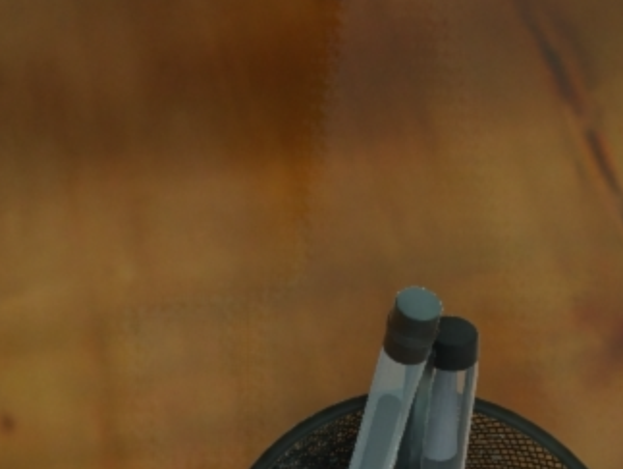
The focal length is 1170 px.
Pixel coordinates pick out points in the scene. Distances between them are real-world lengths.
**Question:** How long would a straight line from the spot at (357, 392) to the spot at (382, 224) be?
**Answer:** About 5.7 centimeters.

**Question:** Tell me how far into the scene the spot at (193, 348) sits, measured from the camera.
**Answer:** About 36.3 centimeters.

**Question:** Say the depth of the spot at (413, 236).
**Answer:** About 38.3 centimeters.

